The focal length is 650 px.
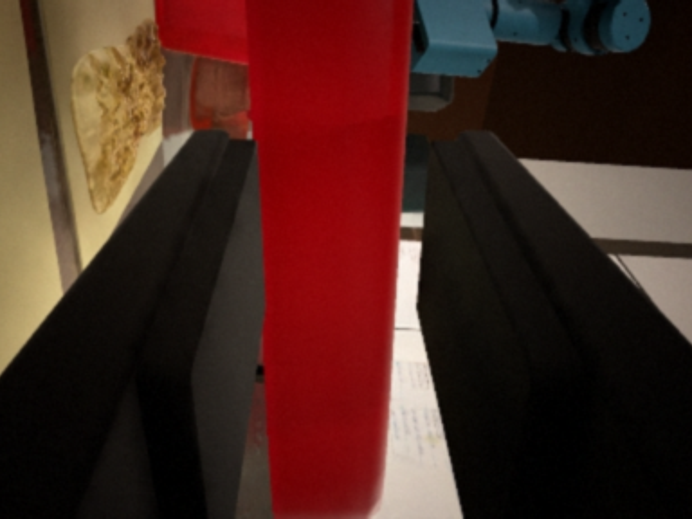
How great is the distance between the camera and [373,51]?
3.09 inches

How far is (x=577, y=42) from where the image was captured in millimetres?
733

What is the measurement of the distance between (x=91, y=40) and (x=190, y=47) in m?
0.175

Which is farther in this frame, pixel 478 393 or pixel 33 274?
pixel 33 274

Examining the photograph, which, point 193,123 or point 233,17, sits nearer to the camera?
point 233,17

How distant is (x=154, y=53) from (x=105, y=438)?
1.652 ft

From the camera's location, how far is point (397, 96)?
82 mm

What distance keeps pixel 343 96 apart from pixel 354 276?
26 mm

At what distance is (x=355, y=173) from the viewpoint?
86 mm

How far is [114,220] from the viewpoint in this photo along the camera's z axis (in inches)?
17.02

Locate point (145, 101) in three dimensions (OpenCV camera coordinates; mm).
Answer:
(-145, -114, 466)

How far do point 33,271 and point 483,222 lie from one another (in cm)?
29.0

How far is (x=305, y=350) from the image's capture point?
0.322 ft

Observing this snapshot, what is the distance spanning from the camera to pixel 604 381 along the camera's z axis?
0.035 metres

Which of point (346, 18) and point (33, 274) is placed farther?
point (33, 274)

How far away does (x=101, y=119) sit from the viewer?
365mm

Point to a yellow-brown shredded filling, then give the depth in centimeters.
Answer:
(114,127), 38.6 centimeters

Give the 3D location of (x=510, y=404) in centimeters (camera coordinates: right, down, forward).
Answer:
(1.0, 0.9, 4.0)
